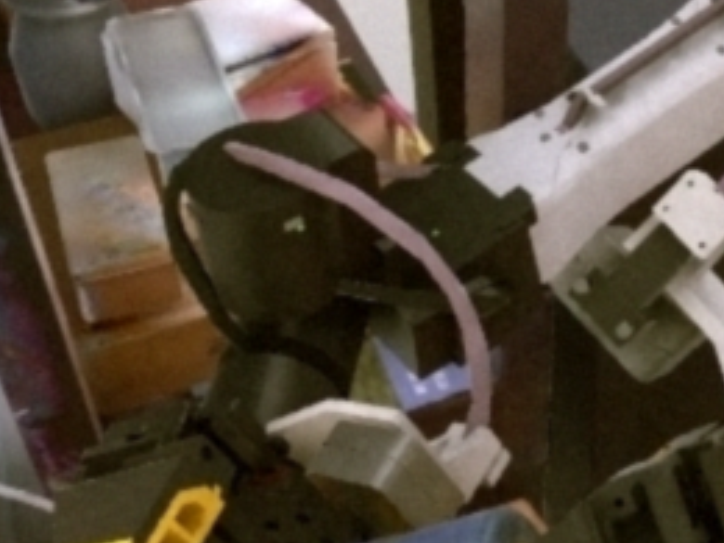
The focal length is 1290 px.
Let me know whether point (536, 321) is farther from the camera than 130 centimetres. True or false? -> false
Let me know whether point (51, 249) is farther from the camera than 210 centimetres. True or false? -> false
Let me know whether point (318, 204) is farther from the camera than 30 centimetres. True or false? -> true
Let me know whether point (37, 40) is farther from the camera than 200 centimetres. True or false? -> false
Let me know whether point (396, 54) is farther from the camera than 300 centimetres. True or false? -> false
Let me know whether point (174, 427) is farther from the camera than 70 centimetres. True or false? -> false
How far apart, point to point, are point (318, 204) and point (396, 54) in cm? Number only. -> 172.9
